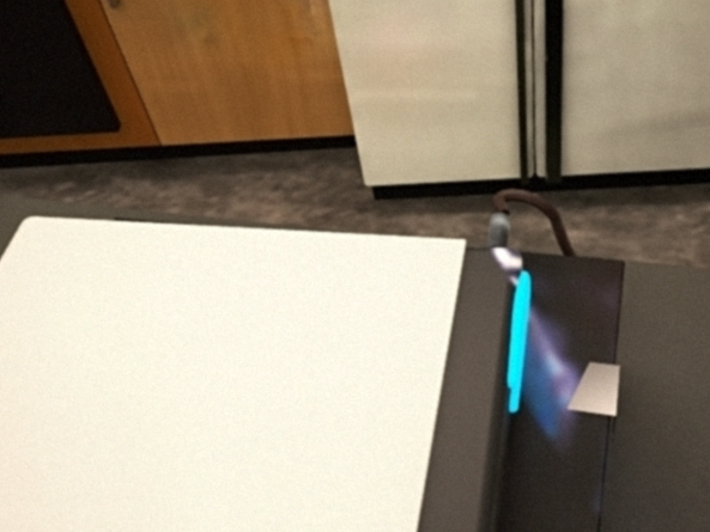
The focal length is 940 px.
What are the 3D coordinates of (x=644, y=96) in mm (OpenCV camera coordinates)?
(491, -288, 1586)

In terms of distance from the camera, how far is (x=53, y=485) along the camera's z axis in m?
0.391

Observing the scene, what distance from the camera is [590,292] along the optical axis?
473mm

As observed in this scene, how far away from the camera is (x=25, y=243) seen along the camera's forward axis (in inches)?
19.42

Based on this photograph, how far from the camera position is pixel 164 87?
6.123ft

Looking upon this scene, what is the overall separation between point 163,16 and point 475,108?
601 millimetres

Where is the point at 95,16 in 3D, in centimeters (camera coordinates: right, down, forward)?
(-48.2, -46.4, 175.3)

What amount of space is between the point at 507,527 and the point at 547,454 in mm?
40

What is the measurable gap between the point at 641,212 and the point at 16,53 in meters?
1.232

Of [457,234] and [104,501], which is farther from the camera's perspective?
[457,234]

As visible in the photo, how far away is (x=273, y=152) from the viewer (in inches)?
81.81

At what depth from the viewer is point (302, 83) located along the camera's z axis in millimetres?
1821

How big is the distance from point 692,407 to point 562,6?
3.466ft

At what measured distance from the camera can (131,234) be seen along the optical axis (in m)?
0.486

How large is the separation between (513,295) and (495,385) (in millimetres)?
51

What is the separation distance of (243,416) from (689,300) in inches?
12.22

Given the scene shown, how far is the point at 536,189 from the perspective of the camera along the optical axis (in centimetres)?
184.5

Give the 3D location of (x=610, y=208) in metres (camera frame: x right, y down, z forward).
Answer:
(0.491, -0.110, 1.796)

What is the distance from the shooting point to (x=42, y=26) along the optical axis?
175.3 centimetres

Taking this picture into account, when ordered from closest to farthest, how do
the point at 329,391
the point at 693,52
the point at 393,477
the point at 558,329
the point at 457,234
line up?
the point at 393,477, the point at 329,391, the point at 558,329, the point at 693,52, the point at 457,234

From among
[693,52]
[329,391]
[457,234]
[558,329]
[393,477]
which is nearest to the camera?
[393,477]

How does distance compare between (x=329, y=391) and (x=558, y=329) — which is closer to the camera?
(x=329, y=391)

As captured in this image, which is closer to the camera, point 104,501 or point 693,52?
point 104,501
